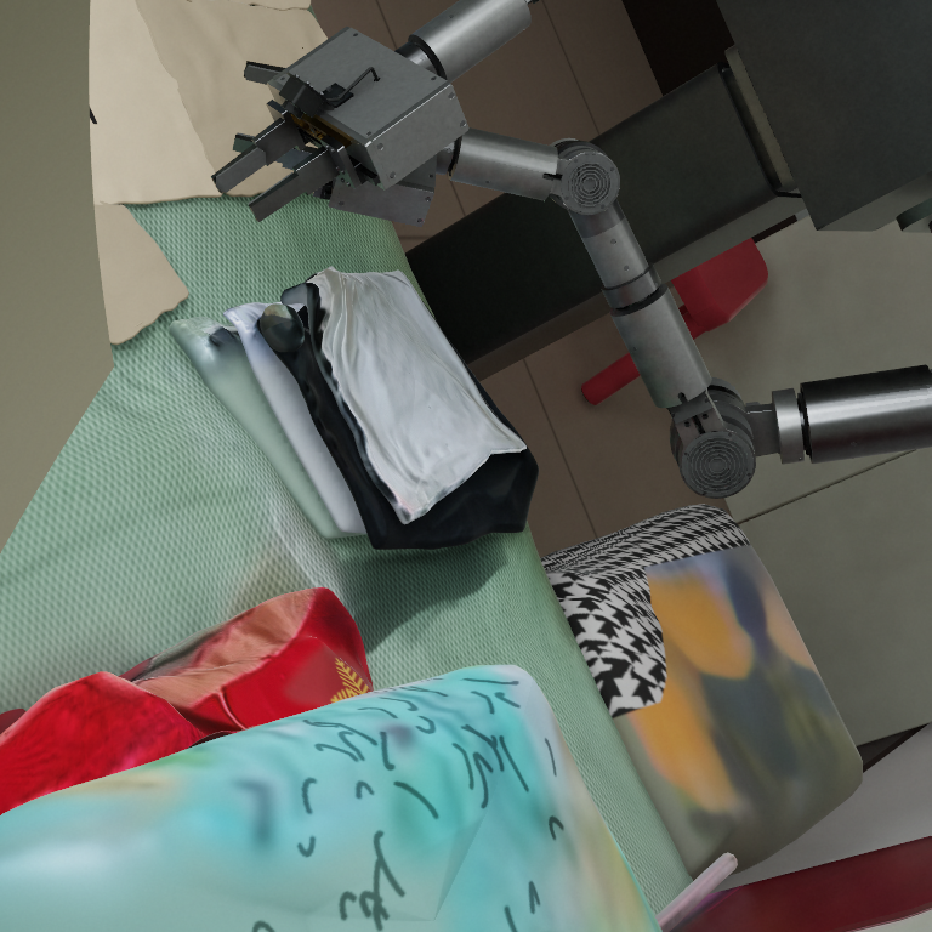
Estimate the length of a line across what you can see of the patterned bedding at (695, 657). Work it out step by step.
Real size ≈ 40.7 cm
Edge pixels: (630, 525), (788, 844)
Size in the image = √((788 - 630)² + (844 - 525)²) = 356 px
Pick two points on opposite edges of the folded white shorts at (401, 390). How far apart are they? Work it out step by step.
Real size ≈ 22.8 cm
Edge pixels: (324, 270), (462, 483)
Size in the image = √((462 - 324)² + (483 - 270)²) = 254 px
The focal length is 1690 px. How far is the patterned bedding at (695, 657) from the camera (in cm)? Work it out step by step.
Distance = focal length × real size / size in the image = 1690 × 40.7 / 356 = 193.2 cm
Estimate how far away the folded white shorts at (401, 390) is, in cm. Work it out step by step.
Distance = focal length × real size / size in the image = 1690 × 22.8 / 254 = 151.7 cm
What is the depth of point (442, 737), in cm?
104.3
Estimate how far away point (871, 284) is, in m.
2.911
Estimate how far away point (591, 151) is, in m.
1.493
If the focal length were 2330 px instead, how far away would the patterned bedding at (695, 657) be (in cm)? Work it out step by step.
Distance = focal length × real size / size in the image = 2330 × 40.7 / 356 = 266.4 cm
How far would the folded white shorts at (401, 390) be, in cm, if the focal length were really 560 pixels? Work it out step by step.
Distance = focal length × real size / size in the image = 560 × 22.8 / 254 = 50.3 cm
